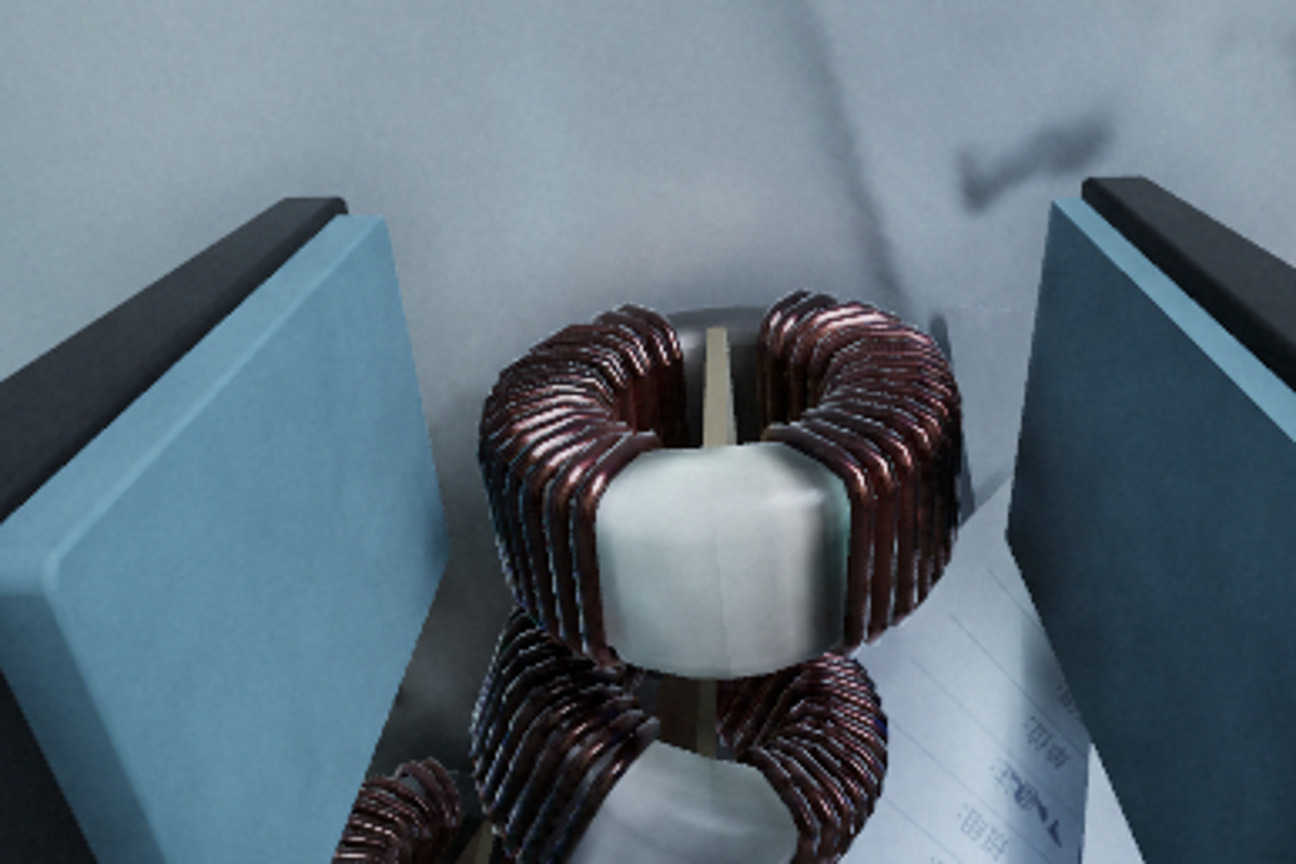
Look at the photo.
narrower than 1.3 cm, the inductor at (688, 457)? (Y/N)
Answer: N
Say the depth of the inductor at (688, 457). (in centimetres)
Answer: about 6.4 cm
